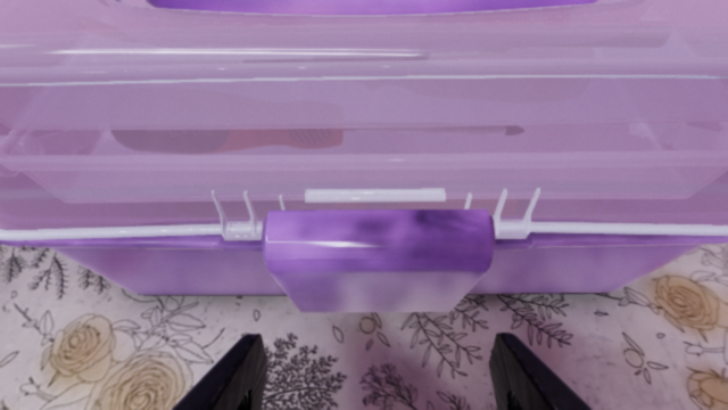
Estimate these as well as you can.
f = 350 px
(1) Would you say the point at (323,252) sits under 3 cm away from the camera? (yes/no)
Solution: no
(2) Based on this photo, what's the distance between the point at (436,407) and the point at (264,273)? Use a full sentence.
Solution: In the real scene, the point at (436,407) and the point at (264,273) are separated by 8.9 cm, point to point.
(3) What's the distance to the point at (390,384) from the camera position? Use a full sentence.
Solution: The range from the camera to the point at (390,384) is 15.0 cm.
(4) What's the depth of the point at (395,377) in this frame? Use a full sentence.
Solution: The camera sees the point at (395,377) at a depth of 15.2 cm.
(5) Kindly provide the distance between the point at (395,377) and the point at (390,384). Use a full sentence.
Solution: The straight-line distance between the point at (395,377) and the point at (390,384) is 0.3 cm.
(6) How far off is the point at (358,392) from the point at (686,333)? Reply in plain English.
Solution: Straight-line distance, the point at (686,333) to the point at (358,392): 15.1 cm.
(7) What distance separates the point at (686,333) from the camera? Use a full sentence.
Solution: The estimated depth of the point at (686,333) from the camera is 16.0 cm.
